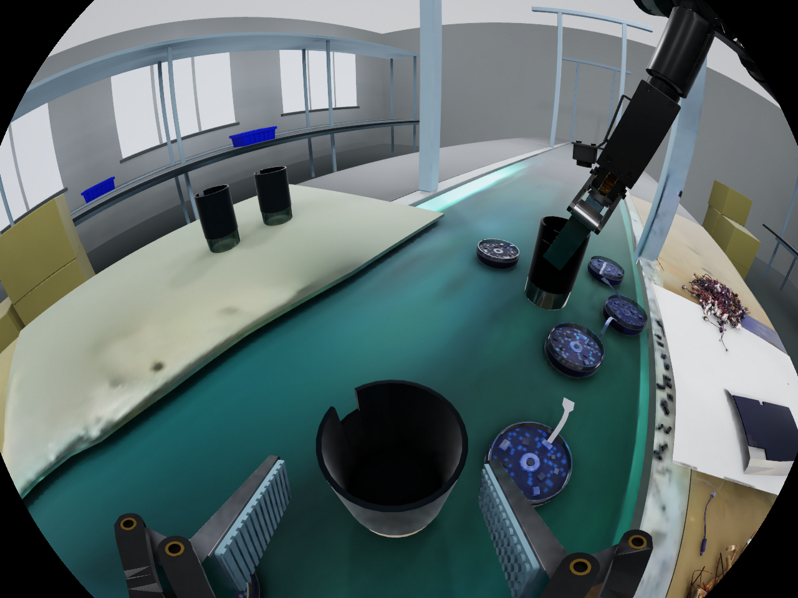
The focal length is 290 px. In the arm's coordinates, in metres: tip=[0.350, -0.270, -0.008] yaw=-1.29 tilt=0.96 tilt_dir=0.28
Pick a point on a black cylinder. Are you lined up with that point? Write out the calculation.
Black cylinder: at (406, 463)
Where the gripper would land, going straight down: (387, 493)
Gap right in the picture: about 0.011 m
Gap up in the picture: about 0.021 m
Picture right, in the arm's axes = (cos(yaw), sin(yaw)) = (cos(-1.29), sin(-1.29)) = (0.277, -0.961)
Picture up, in the arm's axes = (-sin(yaw), cos(yaw)) = (0.961, 0.277)
Move = gap right * picture right + gap up * picture up = 0.011 * (0.277, -0.961) + 0.021 * (0.961, 0.277) = (0.023, -0.005) m
New position = tip + move = (0.350, -0.270) + (0.023, -0.005) = (0.373, -0.275) m
Distance to move = sqrt(0.023^2 + (-0.005)^2) = 0.024 m
Lined up (within 0.02 m)? 0.024 >= 0.02, so no
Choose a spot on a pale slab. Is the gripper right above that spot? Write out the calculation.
Pale slab: at (176, 321)
Where the gripper would land, going straight down: (387, 493)
Gap right in the picture: about -0.259 m
Gap up in the picture: about 0.160 m
Picture right, in the arm's axes = (cos(yaw), sin(yaw)) = (cos(-1.29), sin(-1.29)) = (0.277, -0.961)
Picture up, in the arm's axes = (-sin(yaw), cos(yaw)) = (0.961, 0.277)
Move = gap right * picture right + gap up * picture up = -0.259 * (0.277, -0.961) + 0.160 * (0.961, 0.277) = (0.082, 0.293) m
New position = tip + move = (0.350, -0.270) + (0.082, 0.293) = (0.432, 0.023) m
Distance to move = sqrt(0.082^2 + 0.293^2) = 0.304 m
Lined up (within 0.02 m)? 0.304 >= 0.02, so no
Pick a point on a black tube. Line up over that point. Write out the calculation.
Black tube: at (223, 230)
Where the gripper would land, going straight down: (387, 493)
Gap right in the picture: about -0.271 m
Gap up in the picture: about 0.338 m
Picture right, in the arm's axes = (cos(yaw), sin(yaw)) = (cos(-1.29), sin(-1.29)) = (0.277, -0.961)
Picture up, in the arm's axes = (-sin(yaw), cos(yaw)) = (0.961, 0.277)
Move = gap right * picture right + gap up * picture up = -0.271 * (0.277, -0.961) + 0.338 * (0.961, 0.277) = (0.250, 0.354) m
New position = tip + move = (0.350, -0.270) + (0.250, 0.354) = (0.600, 0.084) m
Distance to move = sqrt(0.250^2 + 0.354^2) = 0.433 m
Lined up already (within 0.02 m)? 0.433 >= 0.02, so no
